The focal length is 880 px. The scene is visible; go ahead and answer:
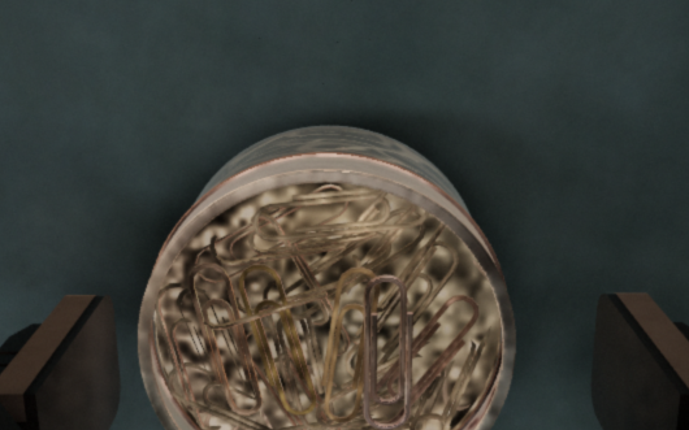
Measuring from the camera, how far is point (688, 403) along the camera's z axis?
0.365 ft

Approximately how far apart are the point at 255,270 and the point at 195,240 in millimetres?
11

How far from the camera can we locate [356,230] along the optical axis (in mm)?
140

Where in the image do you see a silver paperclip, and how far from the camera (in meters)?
(369,389), 0.147 meters

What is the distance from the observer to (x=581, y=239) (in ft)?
0.562

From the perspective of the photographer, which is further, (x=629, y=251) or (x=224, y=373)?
(x=629, y=251)

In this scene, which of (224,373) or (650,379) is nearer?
(650,379)

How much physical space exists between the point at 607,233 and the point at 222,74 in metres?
0.079

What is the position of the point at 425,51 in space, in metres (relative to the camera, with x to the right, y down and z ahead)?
(0.015, -0.030, 0.160)

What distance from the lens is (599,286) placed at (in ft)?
0.571

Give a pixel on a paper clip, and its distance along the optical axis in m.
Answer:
[206,265], 0.143 m

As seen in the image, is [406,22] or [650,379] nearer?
[650,379]

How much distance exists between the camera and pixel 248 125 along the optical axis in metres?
0.165

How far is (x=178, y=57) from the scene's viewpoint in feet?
0.527

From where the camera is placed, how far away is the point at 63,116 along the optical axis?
0.538ft

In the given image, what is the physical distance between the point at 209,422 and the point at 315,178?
51 millimetres

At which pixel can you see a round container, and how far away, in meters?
(427, 189), 0.137 meters

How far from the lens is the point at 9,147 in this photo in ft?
0.544

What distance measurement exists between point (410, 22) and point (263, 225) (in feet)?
0.154

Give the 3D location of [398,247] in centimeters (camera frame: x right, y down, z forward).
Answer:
(0.9, 0.5, 14.3)
